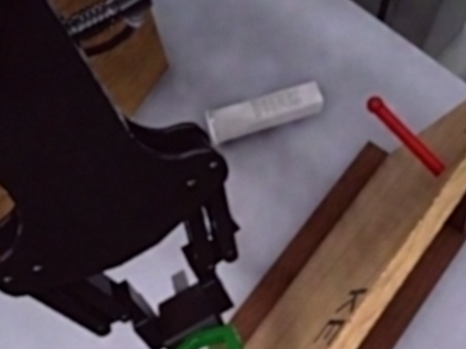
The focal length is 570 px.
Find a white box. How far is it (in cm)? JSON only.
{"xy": [308, 98], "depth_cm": 43.5}
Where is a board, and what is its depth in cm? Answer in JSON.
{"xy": [353, 316], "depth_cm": 21.5}
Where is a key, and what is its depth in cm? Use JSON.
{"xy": [204, 324], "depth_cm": 23.5}
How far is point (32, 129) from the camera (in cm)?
17.1
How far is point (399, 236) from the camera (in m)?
0.239
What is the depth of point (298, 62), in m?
0.468
